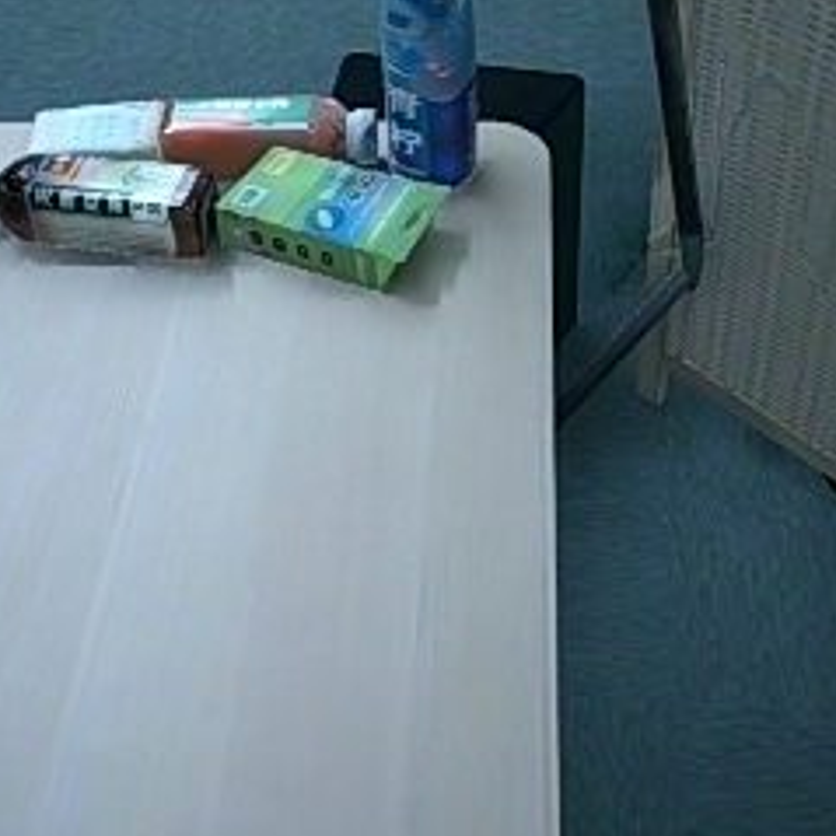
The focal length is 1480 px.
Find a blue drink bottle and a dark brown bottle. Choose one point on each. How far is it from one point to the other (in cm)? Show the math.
Blue drink bottle: at (438, 64), depth ≈ 107.1 cm
Dark brown bottle: at (113, 197), depth ≈ 108.7 cm
Difference in the image plane ≈ 25.6 cm
Depth difference = 108.7 - 107.1 = 1.6 cm
Distance = sqrt(difference in the image plane^2 + depth difference^2) = sqrt(25.6^2 + 1.6^2) = 25.6 cm
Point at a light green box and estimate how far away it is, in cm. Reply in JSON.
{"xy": [316, 236], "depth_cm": 106.7}
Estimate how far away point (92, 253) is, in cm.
113.0
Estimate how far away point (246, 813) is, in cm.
78.0
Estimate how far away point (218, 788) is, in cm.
79.1
